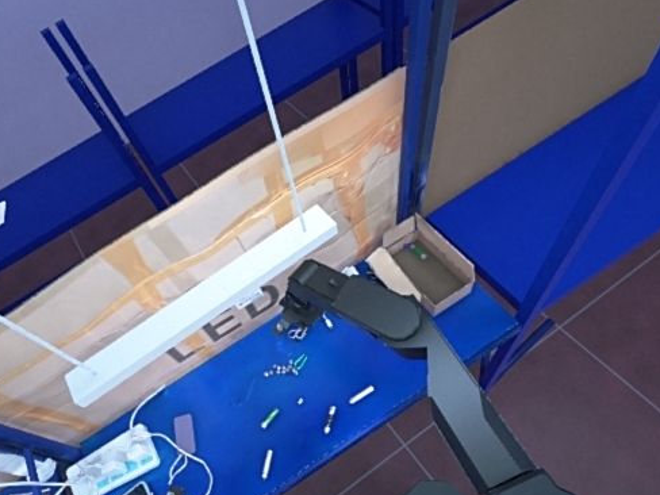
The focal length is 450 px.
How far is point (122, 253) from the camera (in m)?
0.87
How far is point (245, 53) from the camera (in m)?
2.03
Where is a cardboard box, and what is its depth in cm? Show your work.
Pixel: (406, 269)
Edges: (384, 233), (456, 300)
Apparent size = √((456 - 384)² + (300 - 233)²) = 98 px
True size ≈ 25.0 cm
Depth = focal length × true size / apparent size = 450 × 25.0 / 98 = 114.8 cm
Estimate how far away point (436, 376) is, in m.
0.74
